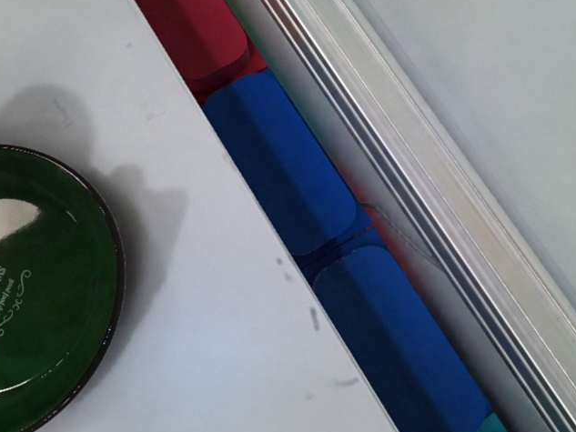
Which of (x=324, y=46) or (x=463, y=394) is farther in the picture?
(x=463, y=394)

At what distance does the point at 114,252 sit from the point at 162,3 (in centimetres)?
46.6

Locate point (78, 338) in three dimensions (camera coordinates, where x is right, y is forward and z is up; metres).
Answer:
(-0.166, 0.312, -0.096)

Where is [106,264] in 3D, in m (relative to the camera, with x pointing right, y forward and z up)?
(-0.146, 0.312, -0.038)

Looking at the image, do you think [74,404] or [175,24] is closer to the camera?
[74,404]

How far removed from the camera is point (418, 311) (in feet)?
1.714

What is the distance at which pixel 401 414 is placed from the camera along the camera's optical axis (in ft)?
1.649

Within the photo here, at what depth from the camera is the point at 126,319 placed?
320mm

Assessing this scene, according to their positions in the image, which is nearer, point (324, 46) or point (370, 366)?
point (324, 46)

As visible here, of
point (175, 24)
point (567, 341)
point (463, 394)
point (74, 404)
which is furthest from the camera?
point (175, 24)

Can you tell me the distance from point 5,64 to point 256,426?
38.8 cm

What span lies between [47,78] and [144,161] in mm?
122

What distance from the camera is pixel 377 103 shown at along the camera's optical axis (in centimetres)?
36.0

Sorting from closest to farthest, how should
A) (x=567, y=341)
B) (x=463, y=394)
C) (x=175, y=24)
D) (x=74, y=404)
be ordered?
(x=74, y=404) < (x=567, y=341) < (x=463, y=394) < (x=175, y=24)

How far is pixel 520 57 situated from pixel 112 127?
0.333m

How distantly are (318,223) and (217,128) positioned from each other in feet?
0.663

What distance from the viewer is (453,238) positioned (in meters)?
0.344

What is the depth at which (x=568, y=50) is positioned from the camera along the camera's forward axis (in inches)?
8.99

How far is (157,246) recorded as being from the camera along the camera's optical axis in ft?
1.082

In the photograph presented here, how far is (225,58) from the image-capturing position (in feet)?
1.880

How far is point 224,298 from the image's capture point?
1.063 ft

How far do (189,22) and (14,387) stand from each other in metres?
0.515

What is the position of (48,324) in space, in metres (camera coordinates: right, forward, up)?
(-0.191, 0.315, -0.086)
